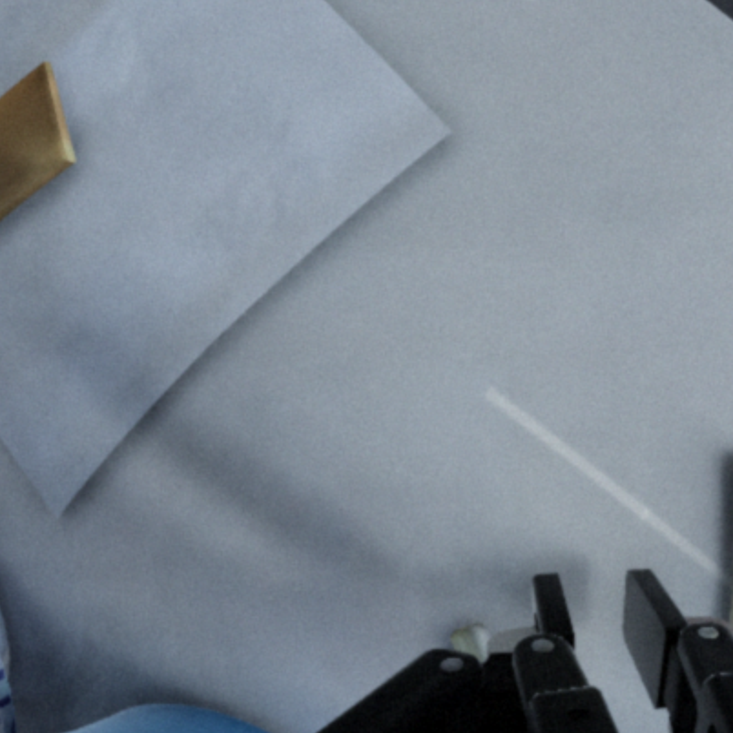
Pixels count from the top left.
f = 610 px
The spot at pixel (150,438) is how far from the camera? It's 18.3 cm away.
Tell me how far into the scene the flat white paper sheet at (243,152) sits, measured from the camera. Maybe 17.0 cm.
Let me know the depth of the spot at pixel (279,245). The spot at pixel (279,245) sits about 16.9 cm away.
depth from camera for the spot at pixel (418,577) Approximately 17.1 cm.
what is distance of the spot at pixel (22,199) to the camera The spot at pixel (22,199) sits about 18.0 cm away.
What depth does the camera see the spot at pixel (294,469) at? The spot at pixel (294,469) sits about 17.5 cm away.
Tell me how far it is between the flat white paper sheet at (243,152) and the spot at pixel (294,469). Approximately 9.3 cm.
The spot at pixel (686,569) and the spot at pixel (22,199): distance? My estimate is 24.1 cm.
